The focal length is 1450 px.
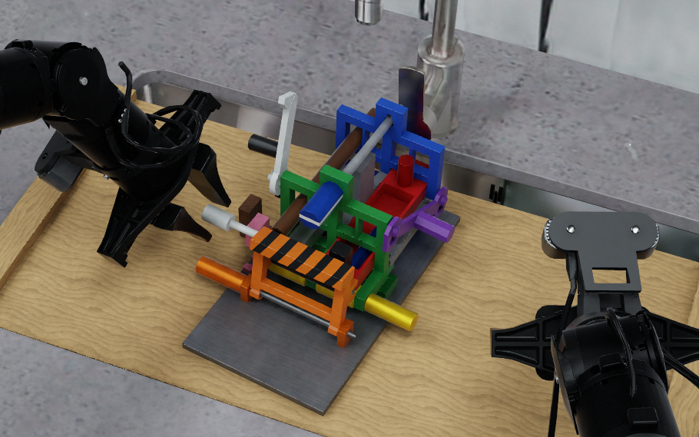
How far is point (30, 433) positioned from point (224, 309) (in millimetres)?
205

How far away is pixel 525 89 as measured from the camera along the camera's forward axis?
151.6 cm

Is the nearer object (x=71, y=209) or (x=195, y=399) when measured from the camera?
(x=195, y=399)

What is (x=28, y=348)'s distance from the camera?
49.86 inches

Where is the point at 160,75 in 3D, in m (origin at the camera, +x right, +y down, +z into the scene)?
(-0.200, -0.151, 1.524)

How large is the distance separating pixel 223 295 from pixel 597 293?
16.25 inches

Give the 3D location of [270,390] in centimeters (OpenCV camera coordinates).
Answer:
(-6.8, 14.9, 125.1)

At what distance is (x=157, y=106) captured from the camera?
4.892 feet

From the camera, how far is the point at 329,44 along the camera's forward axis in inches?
61.22

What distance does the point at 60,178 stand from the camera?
122.4 cm

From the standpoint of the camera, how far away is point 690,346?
41.31 inches

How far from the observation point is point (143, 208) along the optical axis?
3.941 feet

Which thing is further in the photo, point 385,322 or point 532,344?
point 385,322

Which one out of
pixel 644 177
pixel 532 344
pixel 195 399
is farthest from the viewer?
pixel 644 177

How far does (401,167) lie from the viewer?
1.322 meters

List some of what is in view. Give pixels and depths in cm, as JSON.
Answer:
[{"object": "latch", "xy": [287, 103], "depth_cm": 124.9}, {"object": "rod", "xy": [217, 276], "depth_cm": 130.7}]

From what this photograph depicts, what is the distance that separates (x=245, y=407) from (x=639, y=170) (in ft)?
1.562

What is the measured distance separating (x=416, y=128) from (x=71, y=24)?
431 mm
